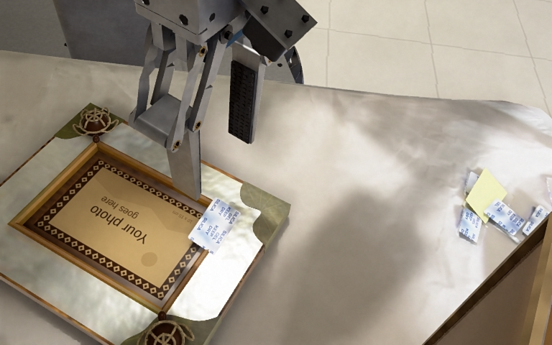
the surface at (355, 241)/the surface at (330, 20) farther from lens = surface at (330, 20)
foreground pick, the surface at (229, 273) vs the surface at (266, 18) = surface at (266, 18)
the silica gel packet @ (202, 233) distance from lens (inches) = 16
